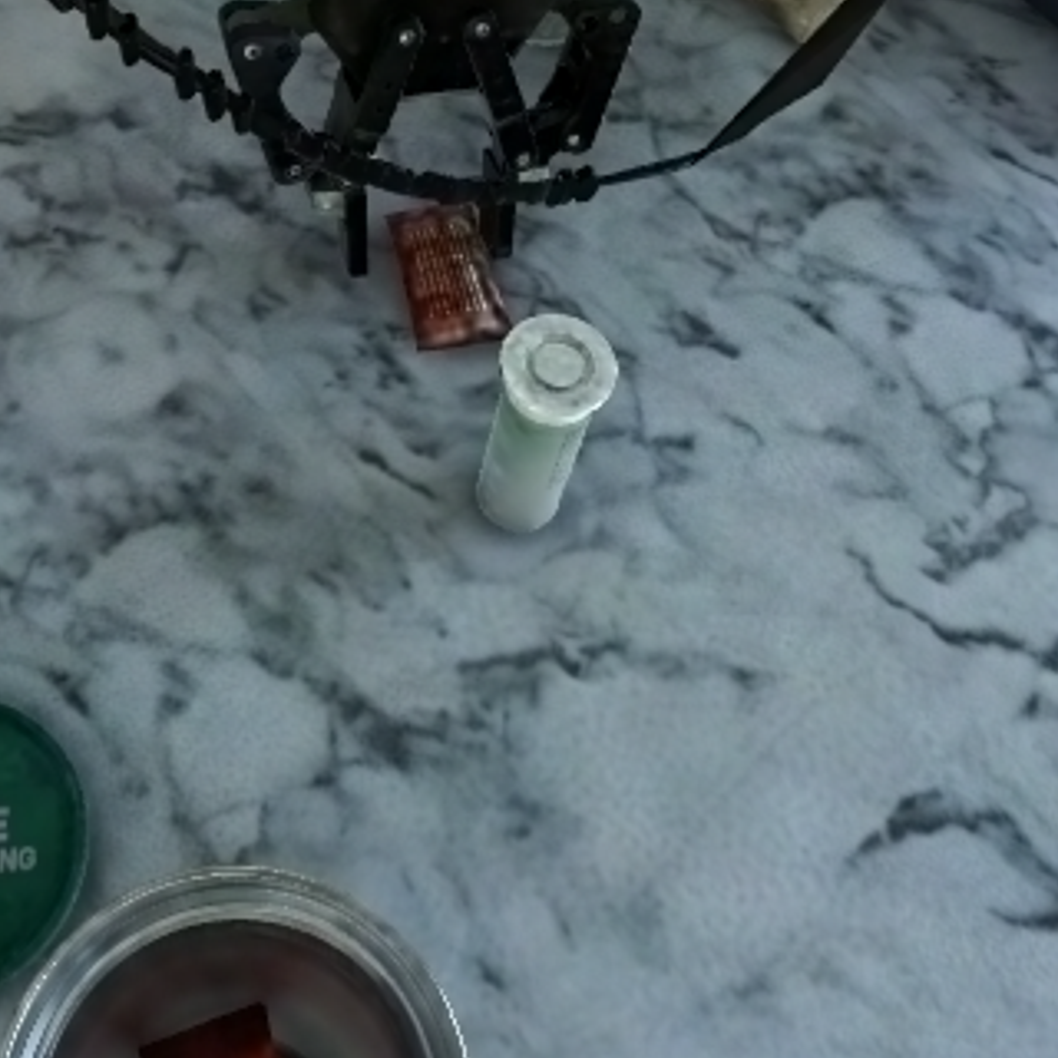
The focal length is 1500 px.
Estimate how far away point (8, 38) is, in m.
0.606
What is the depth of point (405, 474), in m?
0.514
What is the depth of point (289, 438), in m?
0.517
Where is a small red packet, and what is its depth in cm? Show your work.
Pixel: (438, 243)
Edges: (404, 287), (489, 266)
Apparent span = sqrt((489 - 404)**2 + (287 - 266)**2) = 88 px
Real span ~ 3.2 cm
Distance = focal length * real span / apparent span = 1500 * 3.2 / 88 = 54.5 cm
